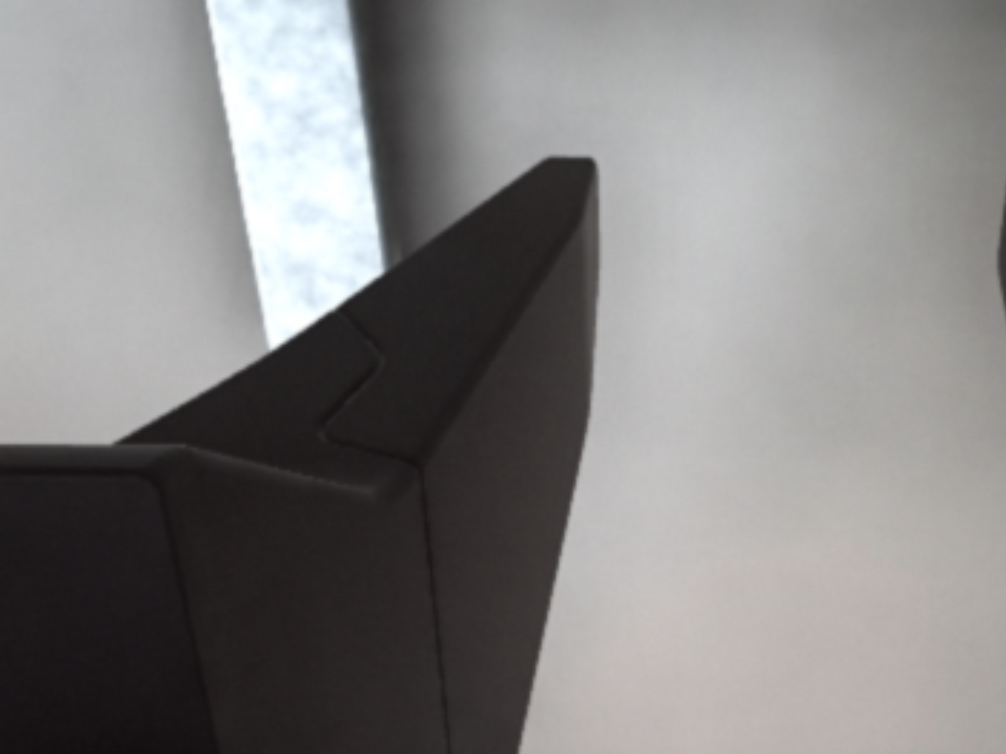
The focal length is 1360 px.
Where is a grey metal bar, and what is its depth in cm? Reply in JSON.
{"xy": [270, 61], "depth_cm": 12.6}
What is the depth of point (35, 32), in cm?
13.0
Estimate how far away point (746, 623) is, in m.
0.166
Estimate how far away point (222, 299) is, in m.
0.144
